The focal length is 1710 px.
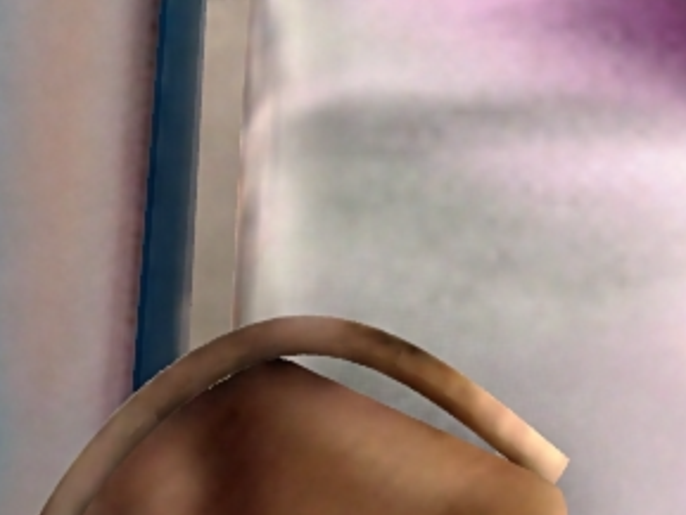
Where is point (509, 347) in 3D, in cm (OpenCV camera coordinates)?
(1.9, 1.0, 19.6)

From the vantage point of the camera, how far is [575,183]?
0.200 m

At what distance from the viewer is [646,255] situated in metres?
0.198

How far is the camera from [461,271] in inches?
7.80

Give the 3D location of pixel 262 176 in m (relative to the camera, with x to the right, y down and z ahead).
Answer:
(-0.010, -0.010, 0.207)

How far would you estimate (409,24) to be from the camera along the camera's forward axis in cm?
20.5

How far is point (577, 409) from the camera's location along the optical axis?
0.637 ft

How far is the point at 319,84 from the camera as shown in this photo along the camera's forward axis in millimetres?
205

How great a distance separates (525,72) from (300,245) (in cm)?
3.4

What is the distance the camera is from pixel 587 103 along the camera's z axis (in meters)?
0.202

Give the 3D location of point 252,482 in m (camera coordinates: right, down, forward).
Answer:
(-0.008, 0.020, 0.154)

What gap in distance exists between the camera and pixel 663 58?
20.3 centimetres

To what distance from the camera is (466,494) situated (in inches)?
6.10
